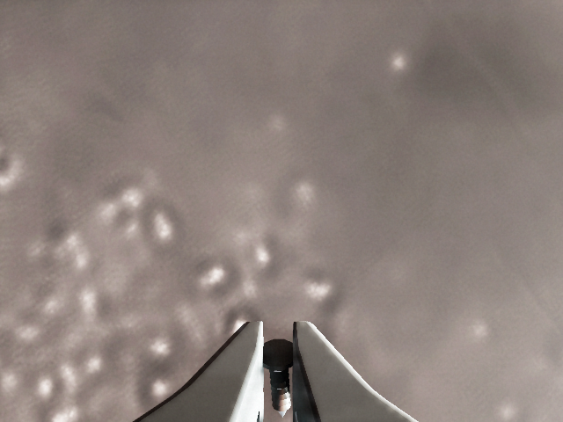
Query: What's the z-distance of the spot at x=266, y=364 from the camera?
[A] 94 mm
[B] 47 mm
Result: [A]
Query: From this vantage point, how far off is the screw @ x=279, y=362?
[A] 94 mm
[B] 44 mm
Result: [A]
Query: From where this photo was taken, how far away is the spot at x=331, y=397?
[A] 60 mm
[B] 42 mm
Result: [A]
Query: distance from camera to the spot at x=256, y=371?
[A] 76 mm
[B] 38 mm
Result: [A]
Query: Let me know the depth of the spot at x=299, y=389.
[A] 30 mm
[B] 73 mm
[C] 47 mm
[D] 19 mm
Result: [B]
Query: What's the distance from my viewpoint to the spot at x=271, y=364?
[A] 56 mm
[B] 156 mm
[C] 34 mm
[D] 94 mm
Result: [D]
